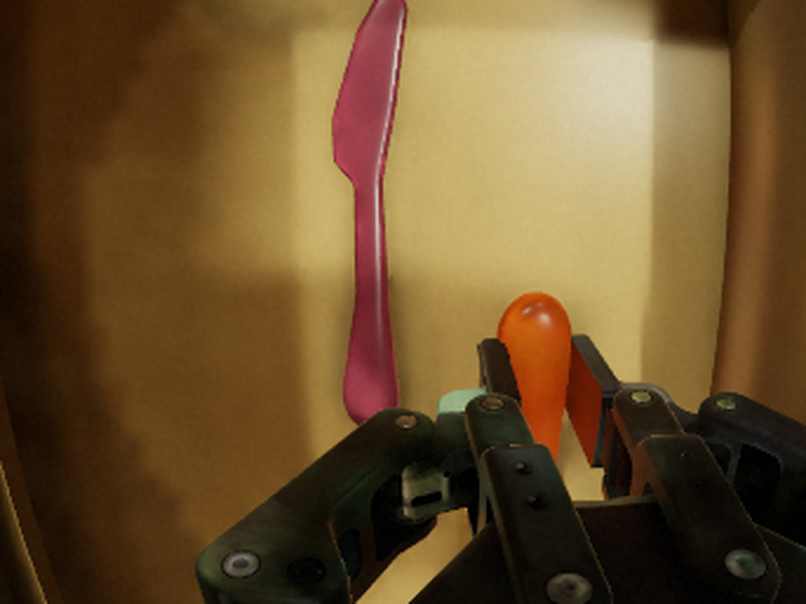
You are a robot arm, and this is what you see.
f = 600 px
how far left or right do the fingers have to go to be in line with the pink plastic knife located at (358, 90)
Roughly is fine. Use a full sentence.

Laterally, the pink plastic knife located at (358, 90) lies away from the gripper tips by 2 in left.

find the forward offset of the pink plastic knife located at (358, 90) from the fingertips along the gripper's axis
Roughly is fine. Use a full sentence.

To be level with the pink plastic knife located at (358, 90), the gripper must still advance 3 in.

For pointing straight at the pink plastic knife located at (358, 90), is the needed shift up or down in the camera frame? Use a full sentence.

In the wrist camera frame, the gripper points at the pink plastic knife located at (358, 90) by going up.

